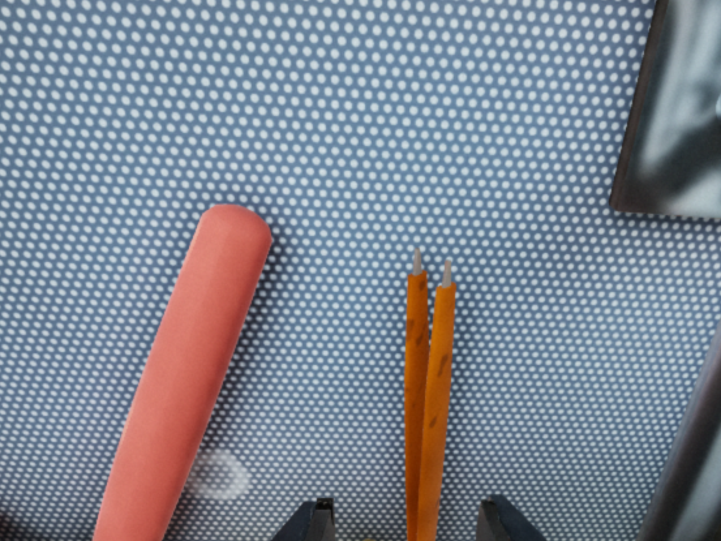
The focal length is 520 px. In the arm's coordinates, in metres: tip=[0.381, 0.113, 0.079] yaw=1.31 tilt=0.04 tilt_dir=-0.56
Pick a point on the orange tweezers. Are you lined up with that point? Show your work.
Orange tweezers: pixel (421, 394)
Going straight down, the gripper lands at: (406, 436)
Offset right in the picture ≈ 0.003 m
Offset up in the picture ≈ 0.010 m
Picture right, in the arm's axes = (cos(yaw), sin(yaw)) = (cos(1.31), sin(1.31)) = (0.258, 0.966)
Picture up, in the arm's axes = (-sin(yaw), cos(yaw)) = (-0.966, 0.258)
Move = offset right × picture right + offset up × picture up = 0.003 × (0.258, 0.966) + 0.010 × (-0.966, 0.258) = (-0.009, 0.005) m
Goal = tip + move = (0.381, 0.113) + (-0.009, 0.005) = (0.372, 0.118) m
Distance to move = √((-0.009)² + 0.005²) = 0.010 m
Lined up (within 0.02 m)? 0.010 < 0.02, so yes
